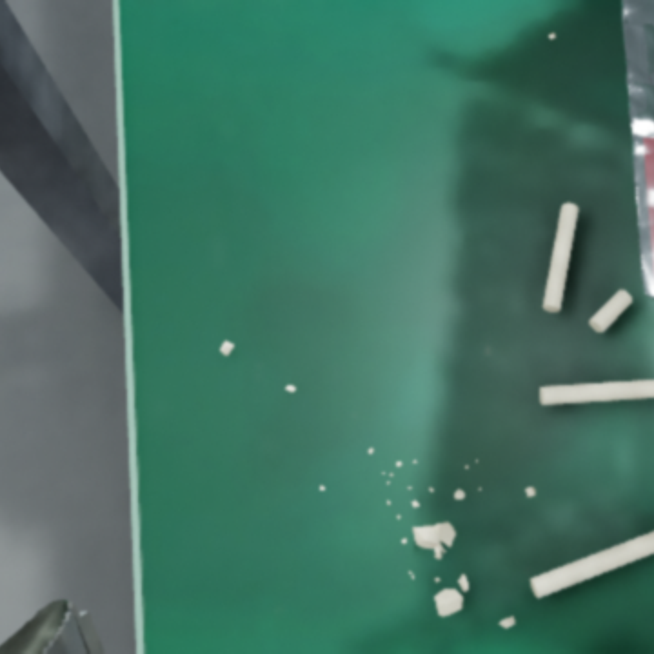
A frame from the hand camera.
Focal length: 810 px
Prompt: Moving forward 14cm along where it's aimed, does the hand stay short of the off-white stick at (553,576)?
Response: no

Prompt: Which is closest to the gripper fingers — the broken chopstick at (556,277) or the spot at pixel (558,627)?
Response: the spot at pixel (558,627)

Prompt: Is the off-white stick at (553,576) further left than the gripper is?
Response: no

